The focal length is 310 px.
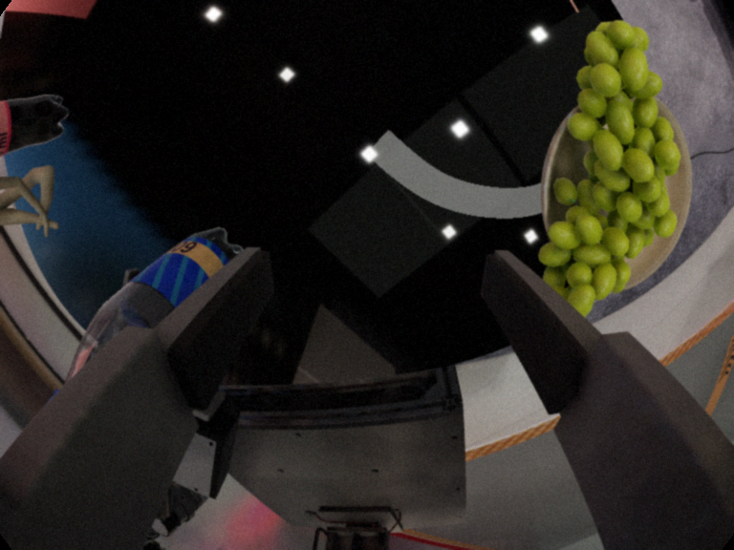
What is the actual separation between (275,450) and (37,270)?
1.427m

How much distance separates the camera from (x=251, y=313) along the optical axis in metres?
0.067

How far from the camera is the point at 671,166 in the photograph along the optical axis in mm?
121

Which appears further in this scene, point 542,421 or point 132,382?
point 542,421

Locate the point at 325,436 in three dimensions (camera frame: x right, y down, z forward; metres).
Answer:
(-0.063, 0.246, 0.424)

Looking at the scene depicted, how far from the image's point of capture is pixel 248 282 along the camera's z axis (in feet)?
0.214

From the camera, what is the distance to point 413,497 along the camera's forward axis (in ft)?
1.713

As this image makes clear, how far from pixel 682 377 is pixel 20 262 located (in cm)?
319.3

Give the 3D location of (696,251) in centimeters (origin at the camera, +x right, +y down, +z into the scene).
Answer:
(108.5, -7.7, 60.1)

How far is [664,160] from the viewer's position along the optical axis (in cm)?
12.1

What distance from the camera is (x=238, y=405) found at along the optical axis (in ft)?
2.002

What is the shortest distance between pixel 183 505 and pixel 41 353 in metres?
1.242

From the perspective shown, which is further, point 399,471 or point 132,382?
point 399,471

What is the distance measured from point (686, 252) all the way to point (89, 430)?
3.929ft

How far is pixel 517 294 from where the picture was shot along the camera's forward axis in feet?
0.193

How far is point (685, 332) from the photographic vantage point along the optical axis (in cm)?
74.3

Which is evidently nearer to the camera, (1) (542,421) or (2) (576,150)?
(2) (576,150)
